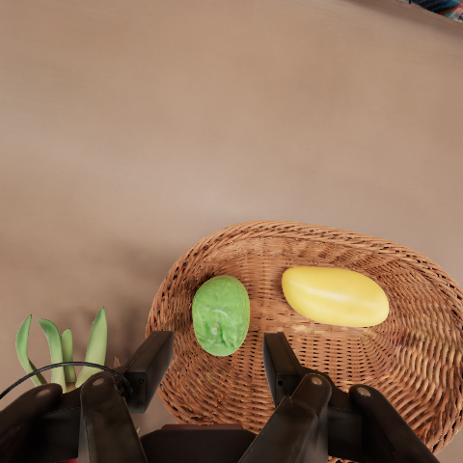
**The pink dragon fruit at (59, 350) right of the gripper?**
No

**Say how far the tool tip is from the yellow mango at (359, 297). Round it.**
15 cm

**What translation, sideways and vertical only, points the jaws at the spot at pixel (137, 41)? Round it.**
Left: 13 cm and up: 37 cm

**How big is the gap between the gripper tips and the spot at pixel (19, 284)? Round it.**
30 cm

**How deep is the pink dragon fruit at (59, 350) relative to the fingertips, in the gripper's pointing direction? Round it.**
4 cm

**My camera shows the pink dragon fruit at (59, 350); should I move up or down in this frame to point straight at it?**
Down

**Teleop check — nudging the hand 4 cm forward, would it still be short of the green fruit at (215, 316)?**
No

